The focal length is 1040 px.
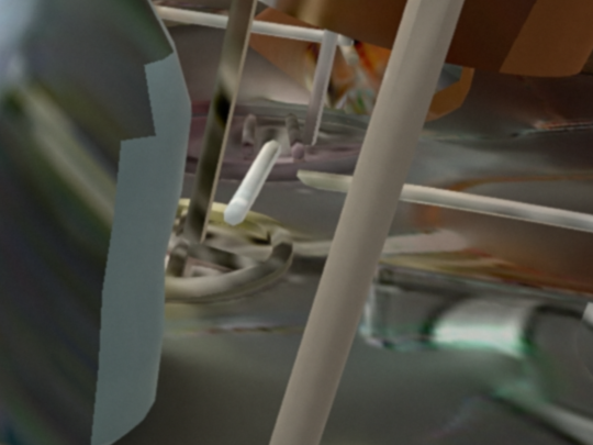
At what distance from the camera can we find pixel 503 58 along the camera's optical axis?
343 millimetres

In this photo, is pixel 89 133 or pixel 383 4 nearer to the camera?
pixel 89 133

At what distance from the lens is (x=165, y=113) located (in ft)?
0.77

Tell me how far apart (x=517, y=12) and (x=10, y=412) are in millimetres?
198

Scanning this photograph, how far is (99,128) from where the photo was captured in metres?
0.22

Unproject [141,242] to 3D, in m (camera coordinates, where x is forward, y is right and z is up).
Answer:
(0.243, -0.036, -0.005)

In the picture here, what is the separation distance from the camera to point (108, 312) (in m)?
0.25

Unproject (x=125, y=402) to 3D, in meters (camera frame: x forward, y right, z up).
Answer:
(0.263, -0.043, -0.046)

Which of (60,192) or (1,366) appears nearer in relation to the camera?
(60,192)

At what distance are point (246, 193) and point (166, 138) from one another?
0.08 metres

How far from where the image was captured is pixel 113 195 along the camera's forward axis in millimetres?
230

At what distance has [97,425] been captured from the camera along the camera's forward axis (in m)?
0.26

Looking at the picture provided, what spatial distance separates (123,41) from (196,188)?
13.5 cm

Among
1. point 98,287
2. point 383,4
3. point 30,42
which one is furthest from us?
point 383,4

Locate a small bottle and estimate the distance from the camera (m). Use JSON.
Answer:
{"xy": [38, 114], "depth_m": 0.219}

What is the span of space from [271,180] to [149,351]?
0.19 meters

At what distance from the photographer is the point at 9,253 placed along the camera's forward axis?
234 millimetres

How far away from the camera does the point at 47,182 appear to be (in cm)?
22.4
